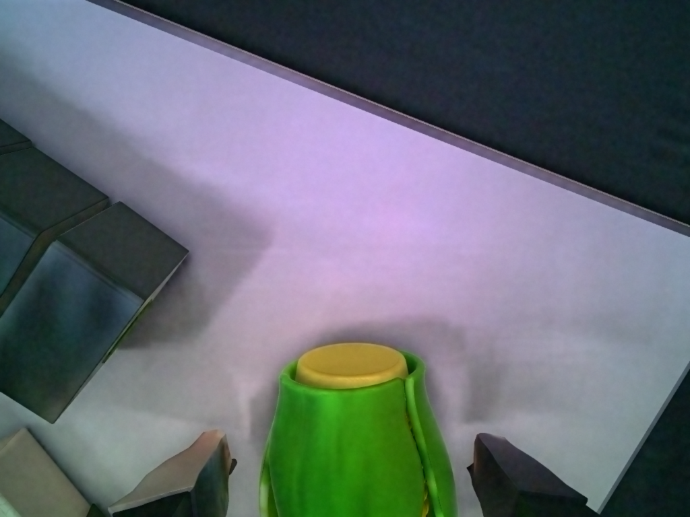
[INFO] closer to camera (the surface at (213, 60) vs the dark segmented block at (96, 289)): The dark segmented block at (96, 289).
[INFO] the surface at (367, 377) depth (from camera): 134 mm.
[INFO] est. distance the surface at (213, 60) to the dark segmented block at (96, 289): 60 mm.
[INFO] real distance the surface at (573, 213) to the surface at (477, 118): 34 mm.
[INFO] the surface at (336, 136) z distance from camera: 147 mm.
[INFO] true distance the surface at (367, 377) to the surface at (336, 136): 58 mm.
